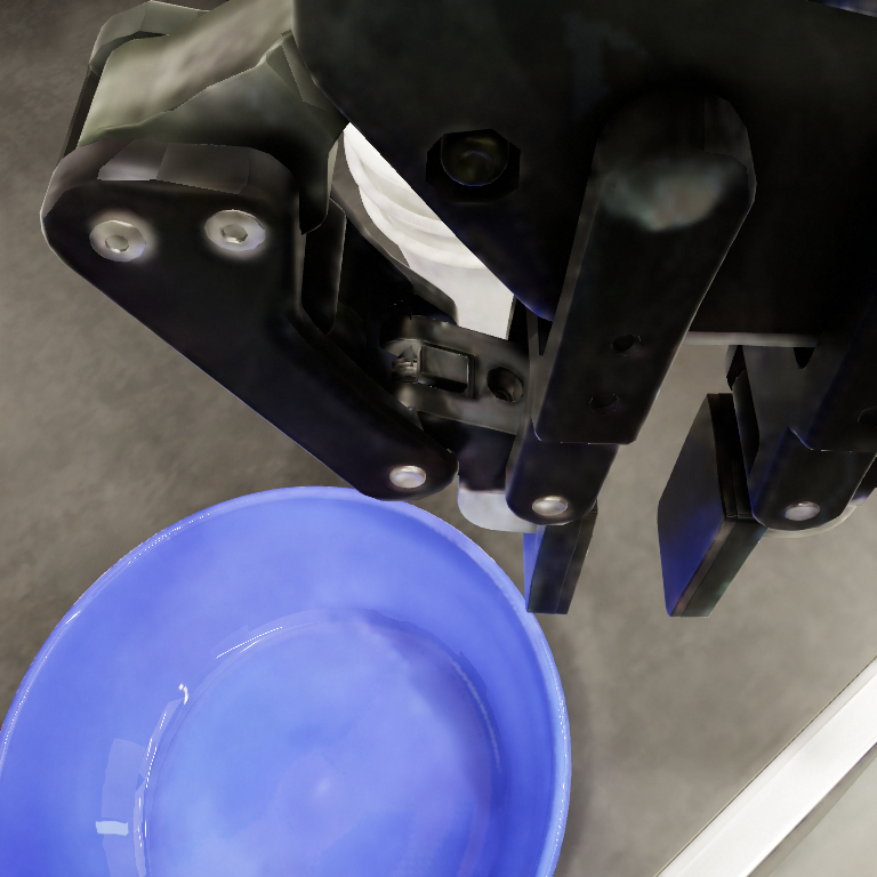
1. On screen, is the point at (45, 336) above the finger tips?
Yes.
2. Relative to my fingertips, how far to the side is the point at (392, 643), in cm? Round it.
4 left
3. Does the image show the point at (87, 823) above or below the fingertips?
Below.
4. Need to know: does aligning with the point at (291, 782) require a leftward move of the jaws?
Yes.
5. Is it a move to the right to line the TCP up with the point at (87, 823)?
No.
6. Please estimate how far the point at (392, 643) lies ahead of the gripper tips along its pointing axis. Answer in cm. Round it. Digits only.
11
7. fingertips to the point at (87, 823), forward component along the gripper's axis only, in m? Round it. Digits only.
0.11
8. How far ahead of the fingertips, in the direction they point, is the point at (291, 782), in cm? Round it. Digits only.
12
